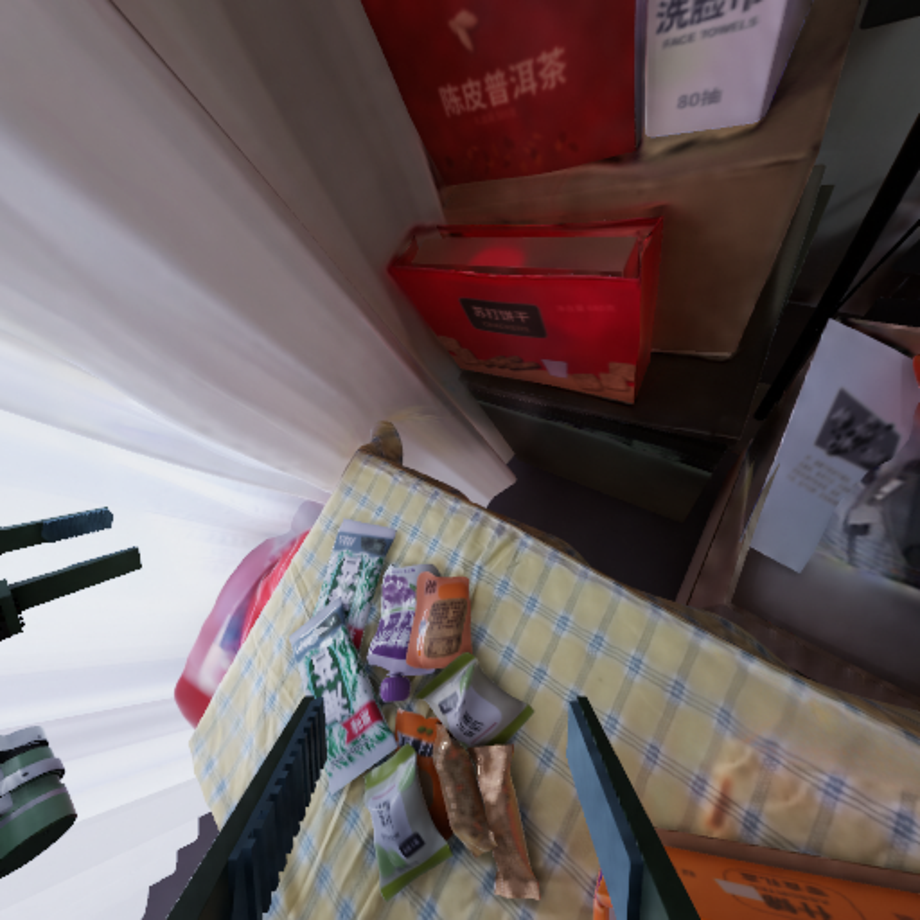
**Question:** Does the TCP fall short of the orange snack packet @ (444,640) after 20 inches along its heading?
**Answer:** Nope.

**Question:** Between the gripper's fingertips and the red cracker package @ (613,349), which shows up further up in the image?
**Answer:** The red cracker package @ (613,349).

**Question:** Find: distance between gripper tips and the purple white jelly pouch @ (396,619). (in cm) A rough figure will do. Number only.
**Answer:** 25

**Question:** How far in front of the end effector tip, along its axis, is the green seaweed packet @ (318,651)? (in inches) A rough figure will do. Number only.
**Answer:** 9

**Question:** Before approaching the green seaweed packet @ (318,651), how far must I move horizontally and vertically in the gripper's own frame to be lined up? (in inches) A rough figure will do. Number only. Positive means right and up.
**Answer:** (-6, -5)

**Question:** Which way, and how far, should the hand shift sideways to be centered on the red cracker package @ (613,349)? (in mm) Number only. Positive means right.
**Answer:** 195

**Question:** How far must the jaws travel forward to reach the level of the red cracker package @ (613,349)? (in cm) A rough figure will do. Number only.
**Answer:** 34

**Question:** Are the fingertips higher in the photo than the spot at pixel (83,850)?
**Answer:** Yep.

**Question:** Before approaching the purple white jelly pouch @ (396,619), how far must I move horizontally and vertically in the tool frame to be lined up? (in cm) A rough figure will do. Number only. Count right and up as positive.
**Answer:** (-6, -9)

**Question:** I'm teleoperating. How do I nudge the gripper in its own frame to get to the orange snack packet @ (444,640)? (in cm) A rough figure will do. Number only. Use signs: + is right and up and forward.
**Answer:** (-1, -9, 19)

